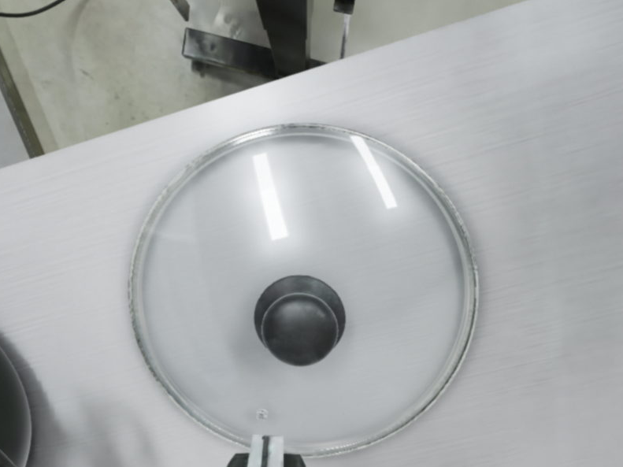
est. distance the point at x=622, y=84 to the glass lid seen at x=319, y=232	0.211 m
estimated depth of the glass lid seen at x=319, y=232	0.233 m
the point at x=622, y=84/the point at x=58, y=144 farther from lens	The point at x=58, y=144
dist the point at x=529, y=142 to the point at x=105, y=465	0.404 m
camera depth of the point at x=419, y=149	0.256 m
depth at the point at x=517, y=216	0.263 m
